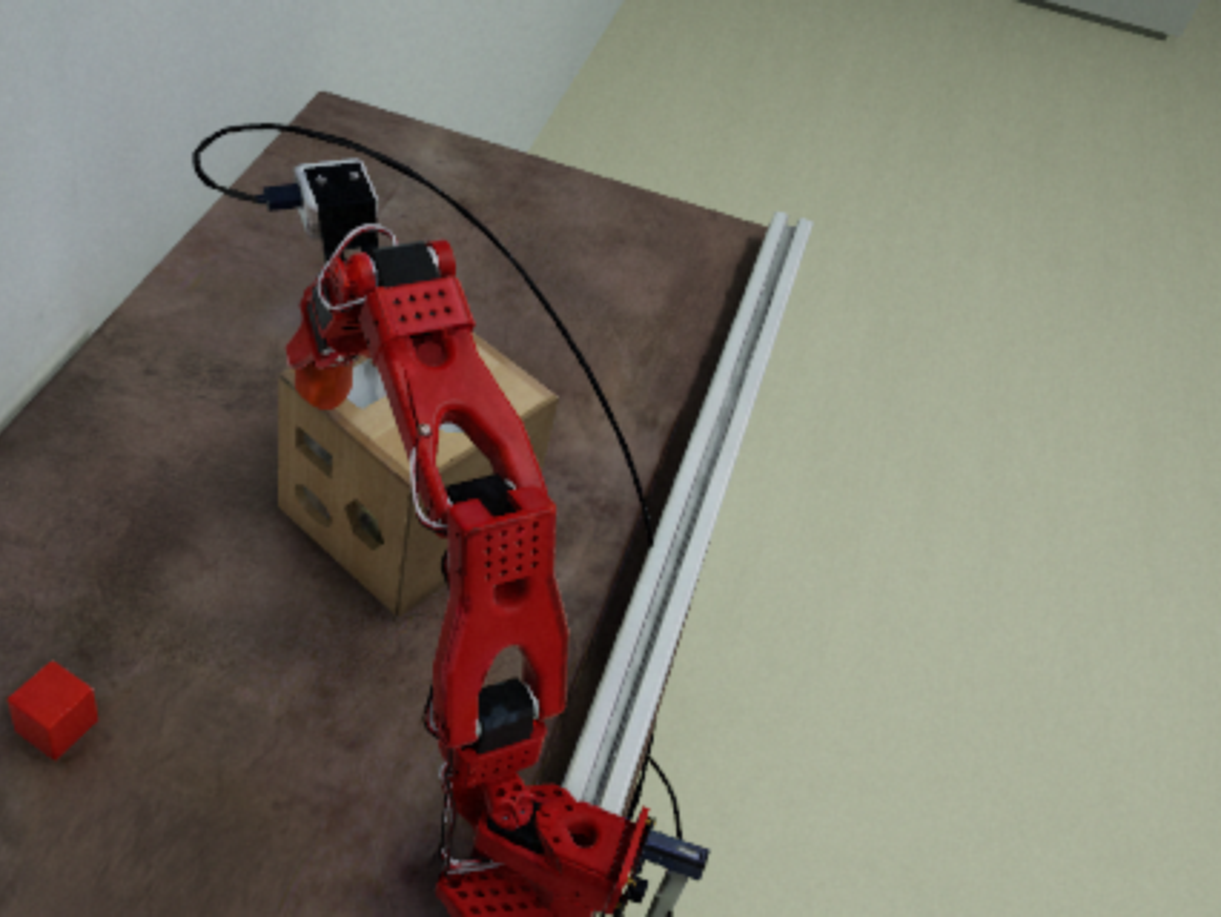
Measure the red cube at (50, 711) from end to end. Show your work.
Physical span: about 5.3 cm
Endpoints: (23, 738), (80, 682)
Span in the image = sqrt((80 - 23)^2 + (738 - 682)^2) = 80 px
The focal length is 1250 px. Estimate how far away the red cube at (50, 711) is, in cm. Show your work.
Depth = focal length * physical span / span in the image = 1250 * 5.3 / 80 = 82.8 cm
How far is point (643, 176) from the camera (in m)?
2.669
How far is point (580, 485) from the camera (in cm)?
100.8
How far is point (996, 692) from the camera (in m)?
1.840
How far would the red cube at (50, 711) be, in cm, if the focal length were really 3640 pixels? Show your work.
Depth = focal length * physical span / span in the image = 3640 * 5.3 / 80 = 241.2 cm
